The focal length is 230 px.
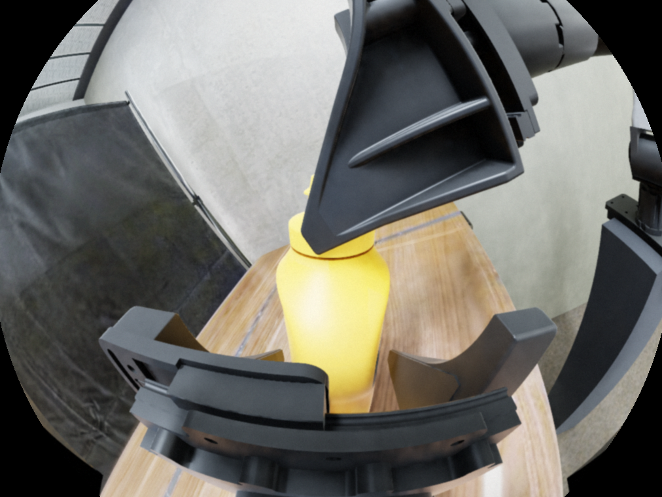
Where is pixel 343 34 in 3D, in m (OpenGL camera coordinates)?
(0.006, 0.112, -0.087)

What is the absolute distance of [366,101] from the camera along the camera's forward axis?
6.3 centimetres

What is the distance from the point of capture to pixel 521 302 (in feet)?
2.568

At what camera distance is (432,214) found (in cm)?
51.6

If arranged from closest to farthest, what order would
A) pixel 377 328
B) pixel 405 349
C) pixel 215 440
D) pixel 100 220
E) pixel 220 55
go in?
pixel 215 440 < pixel 377 328 < pixel 405 349 < pixel 100 220 < pixel 220 55

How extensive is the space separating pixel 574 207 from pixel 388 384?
93.1 centimetres

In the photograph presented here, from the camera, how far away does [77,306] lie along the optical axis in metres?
0.301

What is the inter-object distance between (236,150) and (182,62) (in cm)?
46.8

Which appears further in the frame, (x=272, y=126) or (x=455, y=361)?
(x=272, y=126)

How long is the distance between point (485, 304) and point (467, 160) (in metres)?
0.253

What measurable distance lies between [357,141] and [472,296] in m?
0.285

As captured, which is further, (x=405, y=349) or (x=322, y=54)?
(x=322, y=54)

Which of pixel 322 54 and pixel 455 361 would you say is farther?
pixel 322 54

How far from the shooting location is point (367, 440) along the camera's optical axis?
2.5 cm

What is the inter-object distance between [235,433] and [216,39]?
0.973 meters

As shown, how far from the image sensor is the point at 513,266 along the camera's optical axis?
71.3 cm

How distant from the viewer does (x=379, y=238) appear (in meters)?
0.551

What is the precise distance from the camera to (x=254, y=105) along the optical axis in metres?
0.637

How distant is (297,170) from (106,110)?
77.4cm

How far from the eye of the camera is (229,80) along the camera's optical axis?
0.597 m

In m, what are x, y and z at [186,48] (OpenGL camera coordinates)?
(-0.546, 0.754, -0.532)

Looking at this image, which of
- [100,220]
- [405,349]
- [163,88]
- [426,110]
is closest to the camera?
[426,110]

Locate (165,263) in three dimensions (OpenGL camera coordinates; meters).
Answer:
(-0.507, -0.046, -0.593)
